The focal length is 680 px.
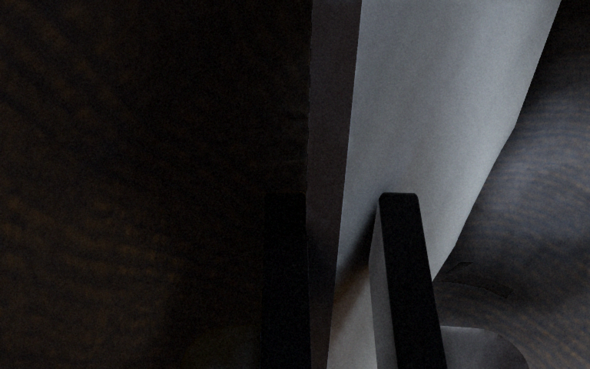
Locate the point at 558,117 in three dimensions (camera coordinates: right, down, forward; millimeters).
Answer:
(88, -23, 229)

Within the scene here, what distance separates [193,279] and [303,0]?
59 millimetres

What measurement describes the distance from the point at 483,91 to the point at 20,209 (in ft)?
0.343

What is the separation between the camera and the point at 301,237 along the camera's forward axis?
0.364 ft

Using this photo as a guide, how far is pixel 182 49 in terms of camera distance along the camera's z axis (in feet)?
0.311

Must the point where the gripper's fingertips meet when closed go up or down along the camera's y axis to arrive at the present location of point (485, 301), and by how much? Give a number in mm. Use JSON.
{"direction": "down", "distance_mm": 33}

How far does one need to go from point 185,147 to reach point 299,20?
29 millimetres

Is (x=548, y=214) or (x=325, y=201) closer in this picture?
(x=325, y=201)

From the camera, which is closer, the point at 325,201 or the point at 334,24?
the point at 334,24

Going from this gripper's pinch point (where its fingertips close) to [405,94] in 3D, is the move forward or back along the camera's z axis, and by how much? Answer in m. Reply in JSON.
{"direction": "back", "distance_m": 0.023}

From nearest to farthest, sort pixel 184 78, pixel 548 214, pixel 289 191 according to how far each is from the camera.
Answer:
1. pixel 184 78
2. pixel 289 191
3. pixel 548 214

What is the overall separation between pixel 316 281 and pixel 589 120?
0.145 meters

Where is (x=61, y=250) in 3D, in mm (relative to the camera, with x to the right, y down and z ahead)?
(-34, 10, 100)

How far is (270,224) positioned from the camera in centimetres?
11.3

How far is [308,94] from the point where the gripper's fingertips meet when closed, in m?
0.026

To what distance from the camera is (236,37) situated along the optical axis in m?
0.103

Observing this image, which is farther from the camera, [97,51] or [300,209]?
[300,209]

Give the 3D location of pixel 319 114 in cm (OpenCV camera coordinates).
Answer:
(0.3, -0.9, 9.0)

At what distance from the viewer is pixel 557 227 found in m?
0.220

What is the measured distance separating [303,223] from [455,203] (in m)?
0.093

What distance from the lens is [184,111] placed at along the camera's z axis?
0.109 meters

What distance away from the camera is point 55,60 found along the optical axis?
8.1 centimetres

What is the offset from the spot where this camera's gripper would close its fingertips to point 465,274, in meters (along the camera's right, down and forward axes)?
(0.051, 0.023, 0.112)

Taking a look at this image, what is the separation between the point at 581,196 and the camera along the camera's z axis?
8.57 inches

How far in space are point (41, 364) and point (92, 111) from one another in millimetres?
36

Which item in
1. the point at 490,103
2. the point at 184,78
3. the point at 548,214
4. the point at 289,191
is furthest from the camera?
the point at 548,214

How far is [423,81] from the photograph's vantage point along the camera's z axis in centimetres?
10.8
